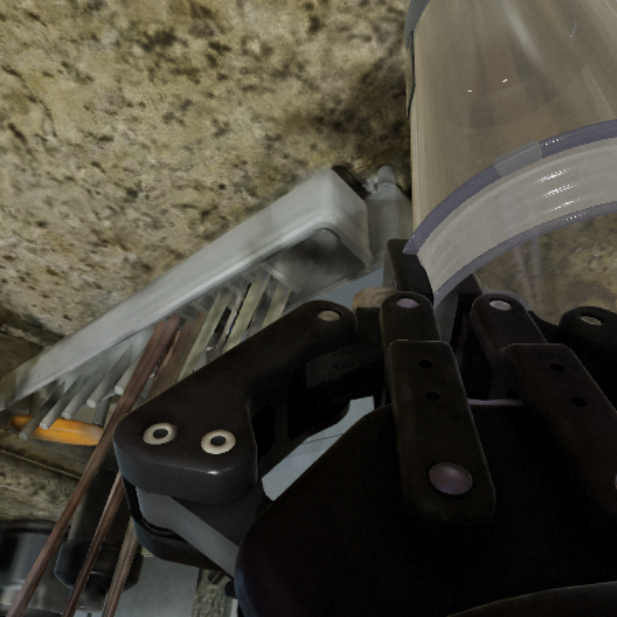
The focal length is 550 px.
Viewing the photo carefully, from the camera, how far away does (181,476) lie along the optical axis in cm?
8.3

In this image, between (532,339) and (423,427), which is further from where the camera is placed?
(532,339)

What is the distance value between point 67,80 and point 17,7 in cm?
4.2

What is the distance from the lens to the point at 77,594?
1.105 ft

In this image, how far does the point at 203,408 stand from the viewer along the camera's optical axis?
9.3cm

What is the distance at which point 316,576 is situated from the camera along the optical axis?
0.068 meters

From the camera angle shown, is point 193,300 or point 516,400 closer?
point 516,400

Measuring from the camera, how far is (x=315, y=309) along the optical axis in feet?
0.400

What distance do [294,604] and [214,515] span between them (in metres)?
0.023

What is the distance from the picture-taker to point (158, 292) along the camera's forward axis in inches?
15.90

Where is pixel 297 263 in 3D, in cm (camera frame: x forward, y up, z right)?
(35.0, 2.8, -0.7)

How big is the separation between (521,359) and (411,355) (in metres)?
0.020

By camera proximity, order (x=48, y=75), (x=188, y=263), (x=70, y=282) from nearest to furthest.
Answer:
(x=48, y=75) → (x=188, y=263) → (x=70, y=282)

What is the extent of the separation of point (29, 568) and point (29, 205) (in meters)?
0.554

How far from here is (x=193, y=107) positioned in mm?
348

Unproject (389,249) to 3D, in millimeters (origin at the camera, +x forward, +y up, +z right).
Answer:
(160, 16, 23)

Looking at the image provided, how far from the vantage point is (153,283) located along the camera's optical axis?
0.418 metres
